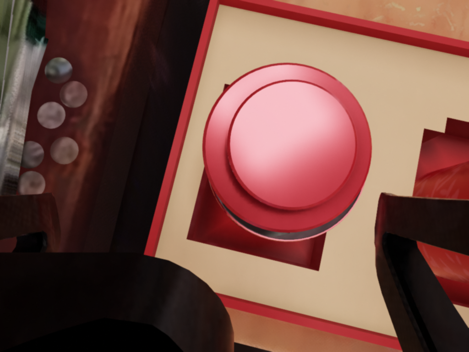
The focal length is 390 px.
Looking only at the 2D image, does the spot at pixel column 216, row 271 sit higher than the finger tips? No
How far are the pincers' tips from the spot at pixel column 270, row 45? Approx. 249 millimeters
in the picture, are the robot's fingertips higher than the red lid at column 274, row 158 No
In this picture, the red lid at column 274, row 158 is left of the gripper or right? Right
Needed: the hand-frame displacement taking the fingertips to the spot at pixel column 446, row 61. 177 millimeters to the right; 25 millimeters up; 236 millimeters forward
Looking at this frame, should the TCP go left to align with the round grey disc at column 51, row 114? Yes
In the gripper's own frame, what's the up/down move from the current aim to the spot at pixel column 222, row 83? 8 millimeters up
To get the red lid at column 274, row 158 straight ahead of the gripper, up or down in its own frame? Down
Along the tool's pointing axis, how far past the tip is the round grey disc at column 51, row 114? Approx. 249 millimeters
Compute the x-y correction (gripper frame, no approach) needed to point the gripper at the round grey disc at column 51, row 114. 155 millimeters to the left; 21 millimeters down
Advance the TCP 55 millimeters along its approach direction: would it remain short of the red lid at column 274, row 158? Yes
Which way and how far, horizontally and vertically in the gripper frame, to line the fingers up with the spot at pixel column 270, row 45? 35 millimeters to the right; 36 millimeters up
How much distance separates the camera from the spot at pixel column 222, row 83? Approx. 315 millimeters
